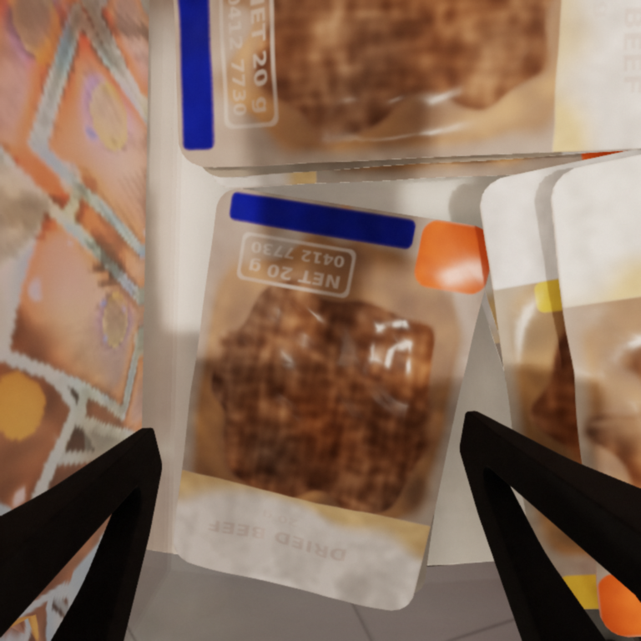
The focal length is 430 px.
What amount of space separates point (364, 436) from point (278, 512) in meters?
0.04

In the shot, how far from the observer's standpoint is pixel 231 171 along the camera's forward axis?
11.7 centimetres

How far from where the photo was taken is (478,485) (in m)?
0.11

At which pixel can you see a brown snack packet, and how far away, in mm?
[284,374], 127 mm

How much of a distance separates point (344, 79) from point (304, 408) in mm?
88

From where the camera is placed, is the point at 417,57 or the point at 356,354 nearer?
the point at 417,57

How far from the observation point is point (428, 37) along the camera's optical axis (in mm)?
96

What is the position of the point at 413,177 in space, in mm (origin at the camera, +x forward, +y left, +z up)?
(119, -26, 40)

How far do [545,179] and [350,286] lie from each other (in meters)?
0.06

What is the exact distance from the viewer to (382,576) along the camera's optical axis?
0.14 m

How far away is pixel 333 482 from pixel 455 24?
0.403 feet

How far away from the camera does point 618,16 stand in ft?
0.31

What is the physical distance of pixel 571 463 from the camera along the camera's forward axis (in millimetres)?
81

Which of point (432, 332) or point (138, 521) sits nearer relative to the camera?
point (138, 521)

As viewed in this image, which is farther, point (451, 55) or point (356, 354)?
point (356, 354)

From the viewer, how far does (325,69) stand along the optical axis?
0.10 metres

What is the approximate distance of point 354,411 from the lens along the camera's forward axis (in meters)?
0.13

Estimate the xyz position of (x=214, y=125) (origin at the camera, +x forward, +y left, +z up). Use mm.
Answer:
(107, 27, 49)
